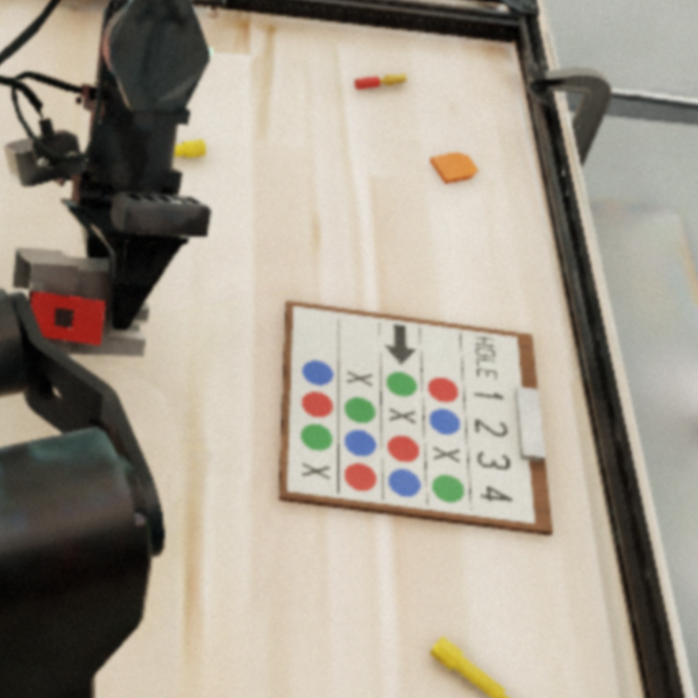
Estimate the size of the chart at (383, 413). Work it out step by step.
Real span: about 18.3 cm
Opposite edges: (281, 400), (542, 434)
Span in the image = sqrt((542 - 281)^2 + (434 - 400)^2) = 263 px
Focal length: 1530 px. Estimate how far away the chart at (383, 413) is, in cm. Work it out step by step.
Distance = focal length * real span / span in the image = 1530 * 18.3 / 263 = 106.5 cm
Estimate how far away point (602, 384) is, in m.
1.097
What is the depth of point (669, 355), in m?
2.286
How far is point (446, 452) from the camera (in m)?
1.048
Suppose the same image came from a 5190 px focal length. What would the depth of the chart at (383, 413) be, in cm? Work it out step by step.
Distance = focal length * real span / span in the image = 5190 * 18.3 / 263 = 361.1 cm
